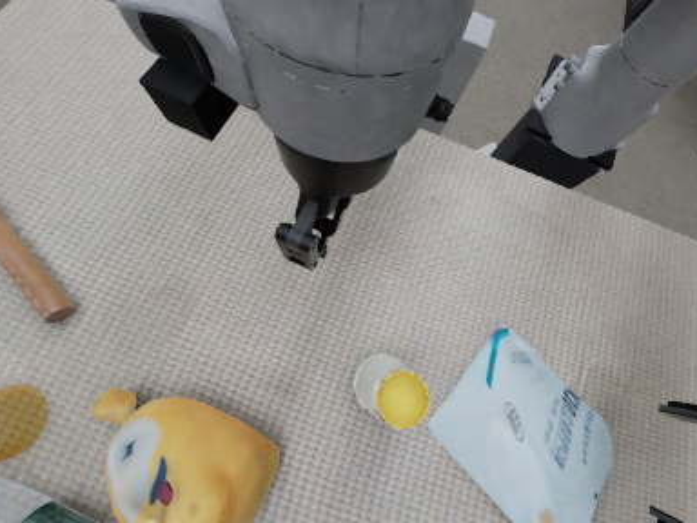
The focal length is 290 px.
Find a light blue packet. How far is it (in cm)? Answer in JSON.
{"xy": [538, 462], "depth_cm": 36.4}
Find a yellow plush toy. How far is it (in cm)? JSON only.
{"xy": [195, 471], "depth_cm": 24.9}
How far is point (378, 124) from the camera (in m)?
0.110
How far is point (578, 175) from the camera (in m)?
0.554
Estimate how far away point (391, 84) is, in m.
0.093
